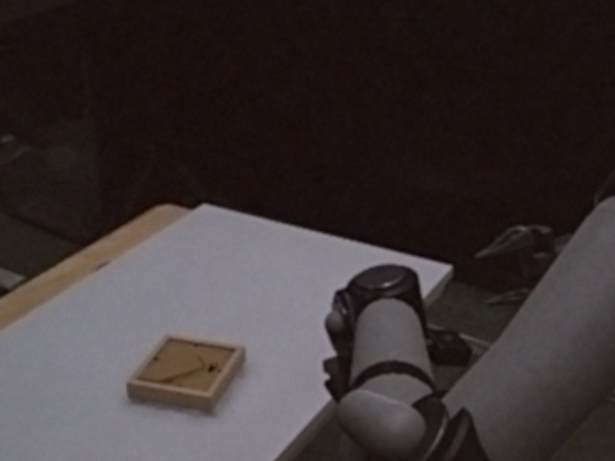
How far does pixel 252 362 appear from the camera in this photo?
1339 mm

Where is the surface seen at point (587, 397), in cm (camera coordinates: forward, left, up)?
(51.5, -15.4, -9.2)

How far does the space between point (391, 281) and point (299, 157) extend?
6.338ft

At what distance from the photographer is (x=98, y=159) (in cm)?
274.9

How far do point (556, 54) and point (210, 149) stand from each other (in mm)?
1171

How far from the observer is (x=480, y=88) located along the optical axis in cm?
232.1

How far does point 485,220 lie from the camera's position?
251.9cm

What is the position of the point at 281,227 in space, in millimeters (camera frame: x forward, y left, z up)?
(1712, 46, 6)

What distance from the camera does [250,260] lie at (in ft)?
5.256

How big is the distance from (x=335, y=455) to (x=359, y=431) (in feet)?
5.083

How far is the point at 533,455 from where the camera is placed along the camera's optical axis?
0.515m

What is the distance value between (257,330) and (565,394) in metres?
0.928

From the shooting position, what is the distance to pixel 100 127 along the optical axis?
2.732 metres

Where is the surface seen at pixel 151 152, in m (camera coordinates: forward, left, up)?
(2.720, 0.440, 0.220)

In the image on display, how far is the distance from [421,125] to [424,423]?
196.5cm

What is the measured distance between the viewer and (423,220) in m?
2.621

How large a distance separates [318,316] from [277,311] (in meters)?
0.064

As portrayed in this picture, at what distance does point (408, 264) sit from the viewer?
157.7 cm
